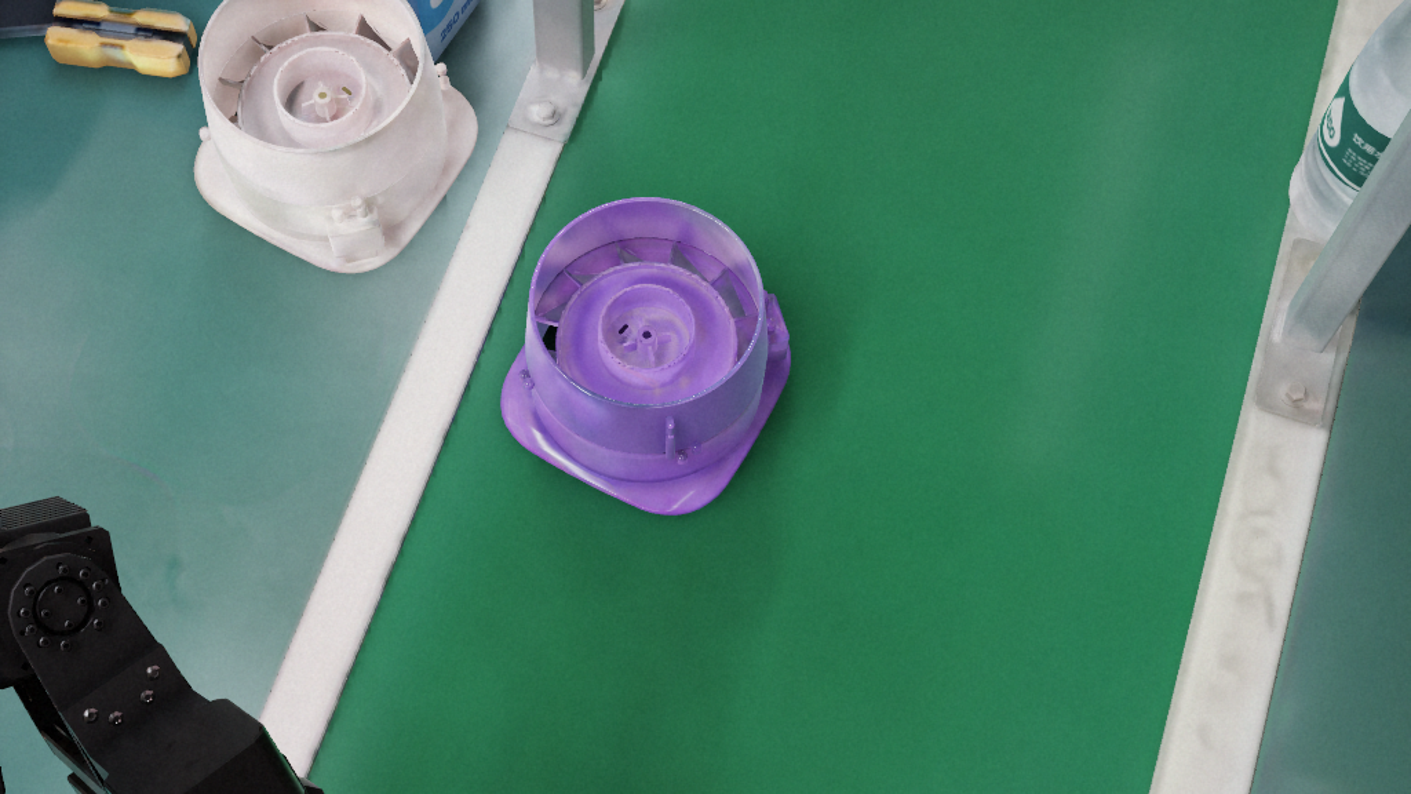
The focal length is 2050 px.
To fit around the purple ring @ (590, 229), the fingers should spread 5.2 inches.
